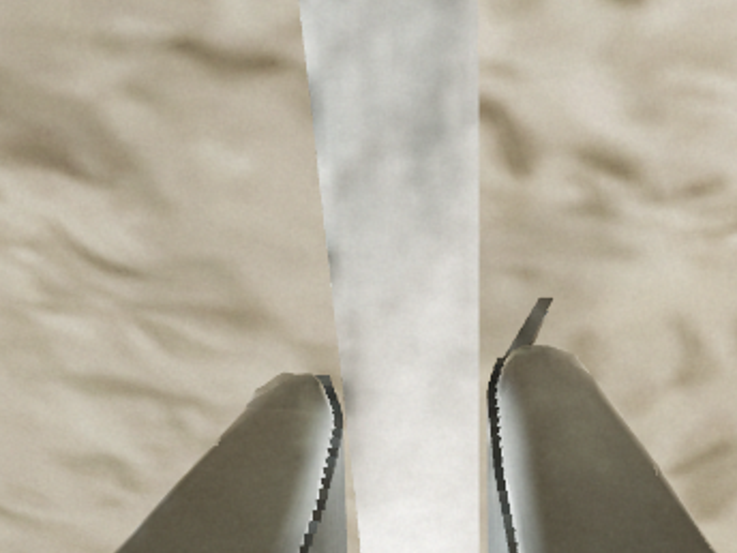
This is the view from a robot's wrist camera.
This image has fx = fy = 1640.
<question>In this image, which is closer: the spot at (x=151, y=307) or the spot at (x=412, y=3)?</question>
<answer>spot at (x=412, y=3)</answer>
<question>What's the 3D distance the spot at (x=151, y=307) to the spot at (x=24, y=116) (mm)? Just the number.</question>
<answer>49</answer>
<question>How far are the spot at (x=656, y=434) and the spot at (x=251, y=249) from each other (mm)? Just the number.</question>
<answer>77</answer>
